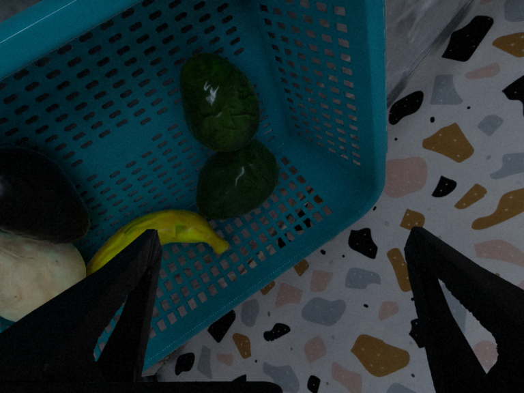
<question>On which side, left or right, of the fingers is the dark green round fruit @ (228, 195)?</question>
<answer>Left</answer>
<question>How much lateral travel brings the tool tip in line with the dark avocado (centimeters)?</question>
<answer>Left by 14.6 cm</answer>
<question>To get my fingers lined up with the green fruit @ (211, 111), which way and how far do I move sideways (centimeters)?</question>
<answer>Left by 4.3 cm</answer>
